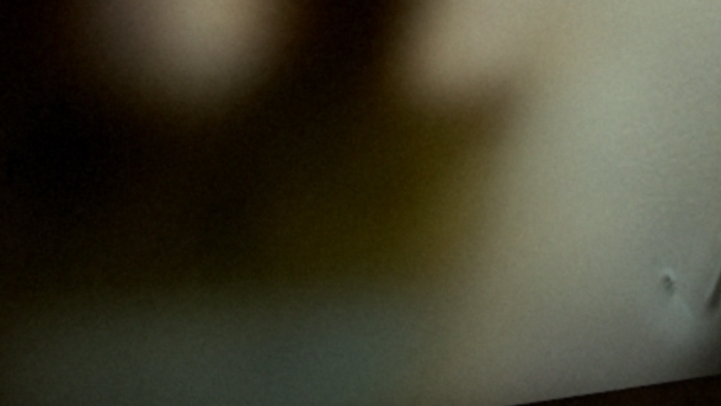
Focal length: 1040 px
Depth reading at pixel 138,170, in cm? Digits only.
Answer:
146
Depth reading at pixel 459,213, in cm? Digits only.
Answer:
177
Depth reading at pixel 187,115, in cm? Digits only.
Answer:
146
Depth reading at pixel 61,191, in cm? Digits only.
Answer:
142
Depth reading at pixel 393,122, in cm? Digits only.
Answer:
163
